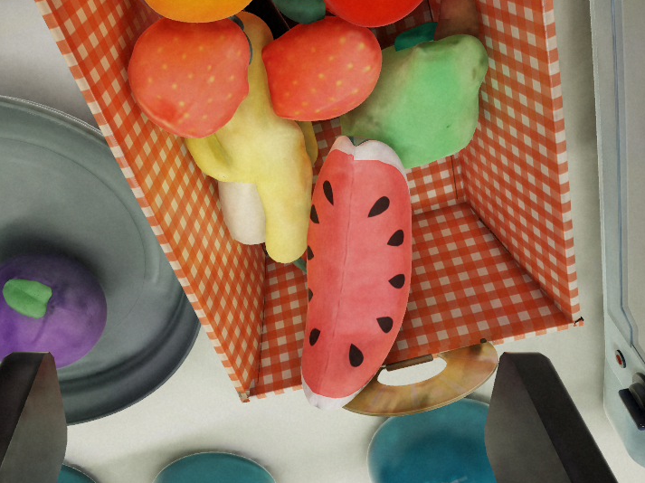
How far back from the lens is the purple toy fruit at [61, 313], in millimetres? Number only.
374
How far laterally do the gripper fingers have to travel to be aligned with the plush strawberry at [297, 63], in millimetres?
right 14
After going 380 millimetres forward, am I still short of the watermelon toy at [365, 261]? (Y/N)
N
how much to move the arm left or right and up or down so it lines up with pixel [150, 28]
Give it in millimetres.
left 48 and up 9
